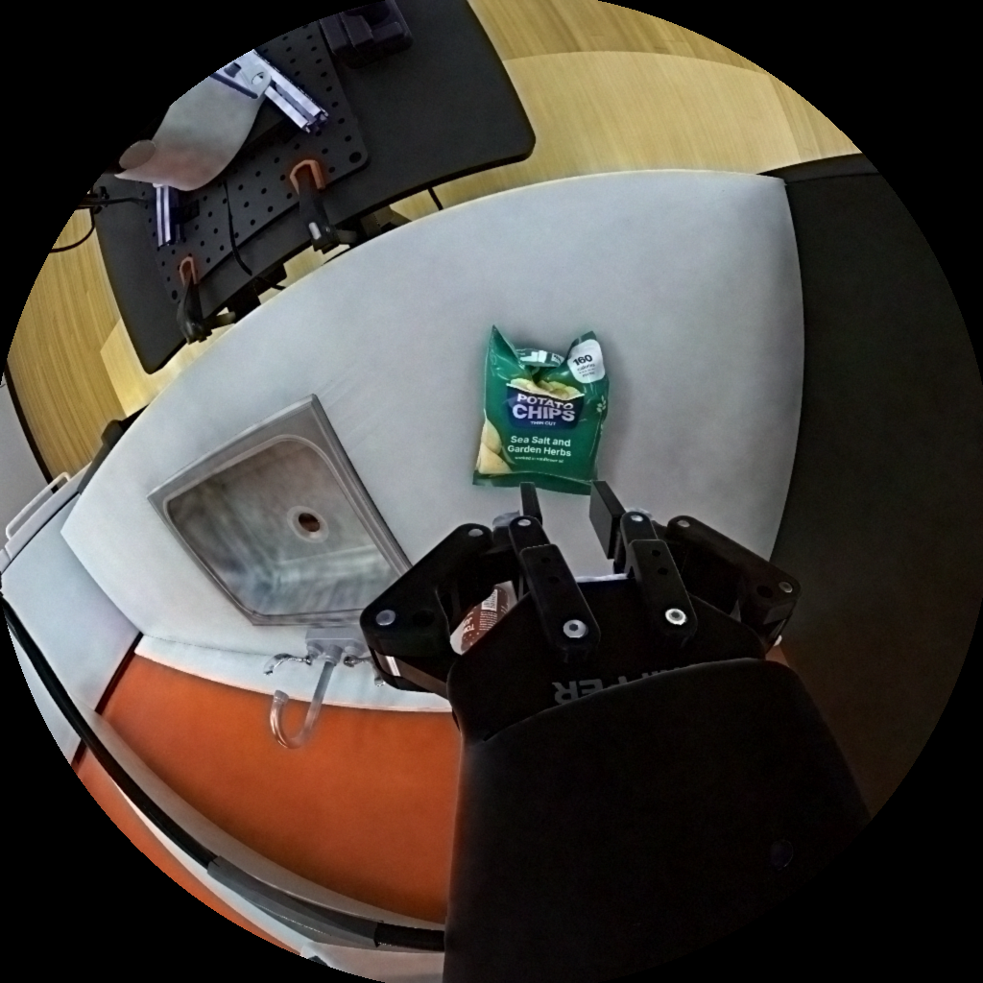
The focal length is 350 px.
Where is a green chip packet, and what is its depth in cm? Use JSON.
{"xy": [522, 392], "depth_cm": 25.7}
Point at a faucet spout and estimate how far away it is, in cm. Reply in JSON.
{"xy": [324, 676], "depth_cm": 49.2}
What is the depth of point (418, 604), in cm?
8.7
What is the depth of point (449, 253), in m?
0.238
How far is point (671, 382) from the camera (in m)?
0.289
